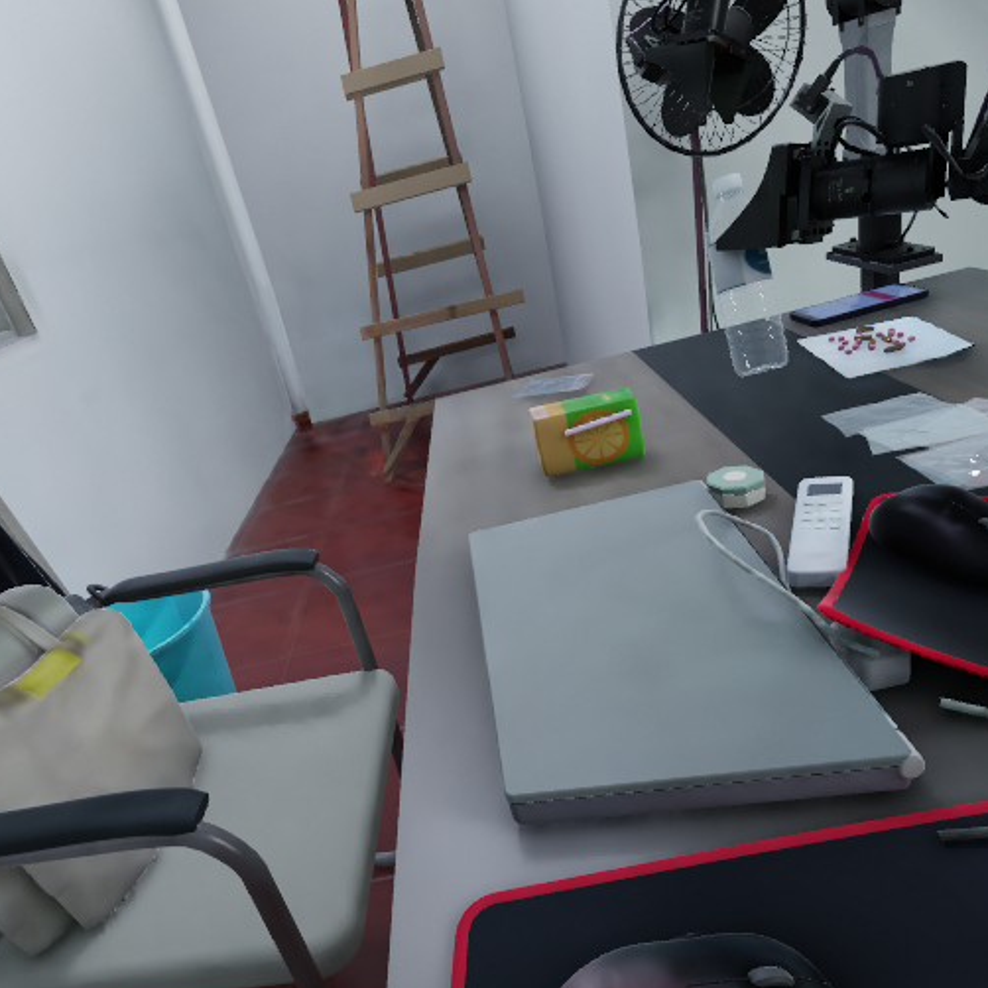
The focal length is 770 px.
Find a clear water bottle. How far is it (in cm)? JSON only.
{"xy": [762, 343], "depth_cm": 88.8}
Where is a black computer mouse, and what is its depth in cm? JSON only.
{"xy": [971, 538], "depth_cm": 48.6}
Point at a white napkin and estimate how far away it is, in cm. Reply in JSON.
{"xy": [864, 359], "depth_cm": 89.1}
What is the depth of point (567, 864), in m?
0.383
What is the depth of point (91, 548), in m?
2.004
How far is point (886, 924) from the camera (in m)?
0.316
